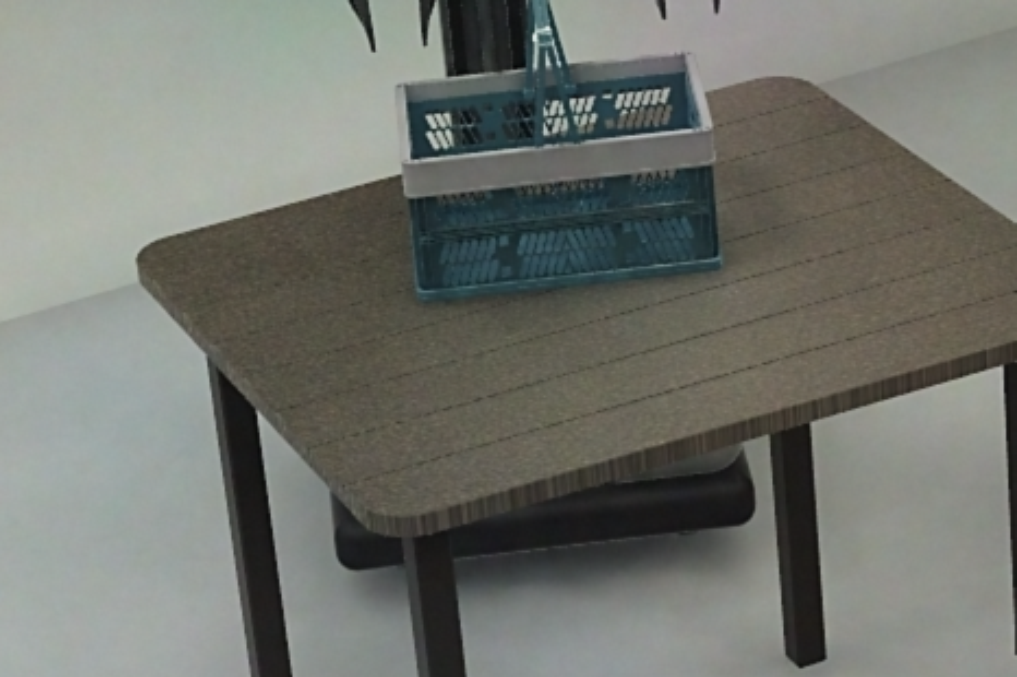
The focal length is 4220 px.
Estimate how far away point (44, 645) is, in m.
4.922
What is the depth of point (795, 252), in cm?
408.9
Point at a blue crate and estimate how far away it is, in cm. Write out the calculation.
Location: (605, 245)
Opposite edges: (401, 159), (713, 125)
Apparent size = √((713 - 401)² + (159 - 125)²) = 314 px
Actual size ≈ 29.9 cm
Depth = focal length × actual size / apparent size = 4220 × 29.9 / 314 = 401.8 cm
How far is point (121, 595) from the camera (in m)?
5.008
